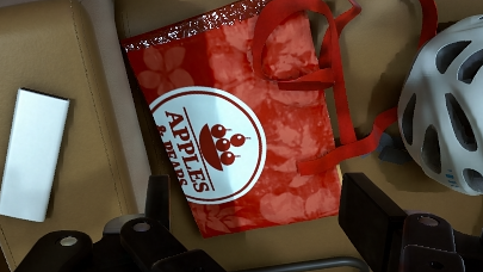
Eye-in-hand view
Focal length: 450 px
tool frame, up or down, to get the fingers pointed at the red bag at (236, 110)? Down
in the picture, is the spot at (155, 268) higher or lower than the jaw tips Lower
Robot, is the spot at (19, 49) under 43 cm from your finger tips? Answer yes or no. Yes
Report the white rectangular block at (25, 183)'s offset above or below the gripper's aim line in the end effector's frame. Down: 5.2 cm
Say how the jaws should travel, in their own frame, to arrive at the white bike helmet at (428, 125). Right: 25.3 cm / down: 7.1 cm / forward: 31.8 cm
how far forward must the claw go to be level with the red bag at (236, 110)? About 35.0 cm
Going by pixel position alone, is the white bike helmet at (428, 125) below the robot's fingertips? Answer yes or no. No
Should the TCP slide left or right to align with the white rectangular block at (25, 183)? Left
